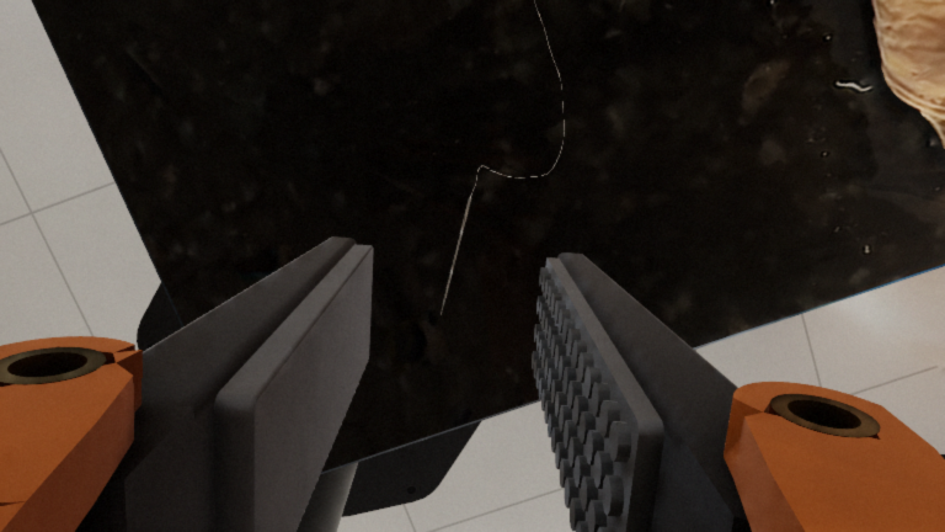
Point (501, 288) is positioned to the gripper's right.
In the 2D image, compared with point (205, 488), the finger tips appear higher.
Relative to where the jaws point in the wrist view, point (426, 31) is 5 cm up.
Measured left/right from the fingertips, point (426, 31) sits 1 cm to the left.
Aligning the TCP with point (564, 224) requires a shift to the right.
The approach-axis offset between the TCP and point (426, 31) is 8 cm.
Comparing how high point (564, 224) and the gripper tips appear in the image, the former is higher.
